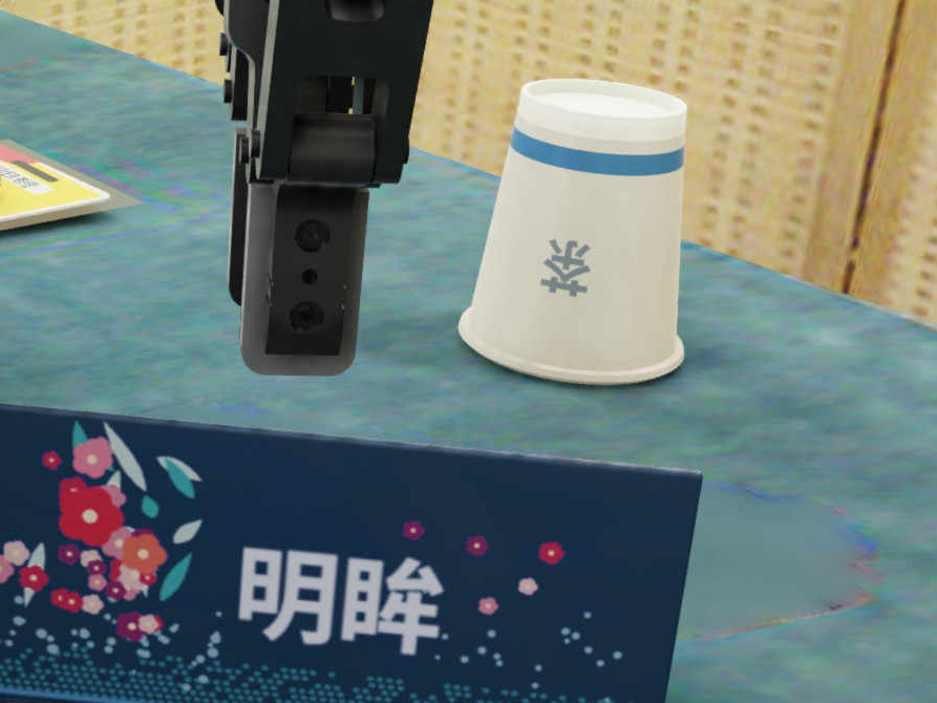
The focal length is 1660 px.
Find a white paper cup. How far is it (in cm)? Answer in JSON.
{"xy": [535, 307], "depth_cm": 51.2}
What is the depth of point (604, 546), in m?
0.273
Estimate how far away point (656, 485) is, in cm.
26.9
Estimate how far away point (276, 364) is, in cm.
31.8
